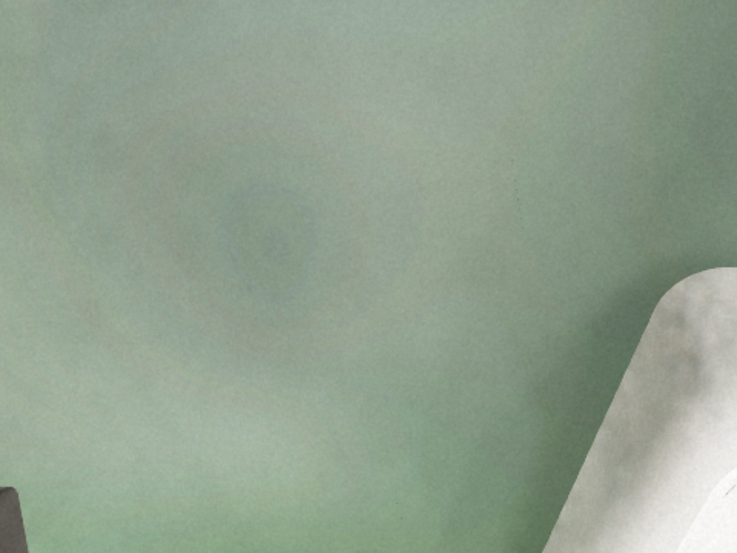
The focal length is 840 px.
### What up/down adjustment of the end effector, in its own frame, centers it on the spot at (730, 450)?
0.194 meters down

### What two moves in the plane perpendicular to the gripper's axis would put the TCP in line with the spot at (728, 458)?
0.189 meters right; 0.197 meters down

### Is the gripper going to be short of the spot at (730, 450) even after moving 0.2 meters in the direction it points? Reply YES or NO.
YES

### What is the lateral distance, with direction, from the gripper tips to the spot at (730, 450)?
0.191 meters right

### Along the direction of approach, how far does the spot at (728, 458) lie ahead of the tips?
Roughly 0.324 meters

